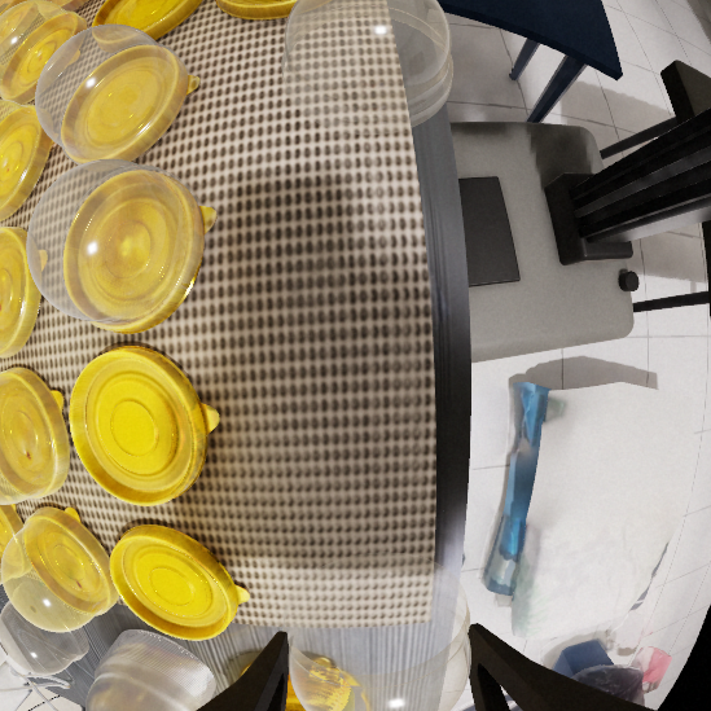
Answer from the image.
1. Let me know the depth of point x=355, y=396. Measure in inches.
5.4
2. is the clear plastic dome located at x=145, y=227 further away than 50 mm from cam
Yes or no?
Yes
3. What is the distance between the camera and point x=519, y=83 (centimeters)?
76.6
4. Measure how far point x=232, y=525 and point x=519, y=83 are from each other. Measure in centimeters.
113.8
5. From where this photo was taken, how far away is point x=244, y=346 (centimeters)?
13.7
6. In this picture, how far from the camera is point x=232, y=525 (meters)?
0.143
